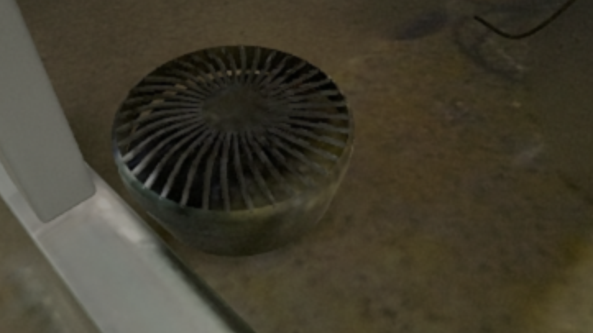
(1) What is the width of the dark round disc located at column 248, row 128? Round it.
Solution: 20 centimetres
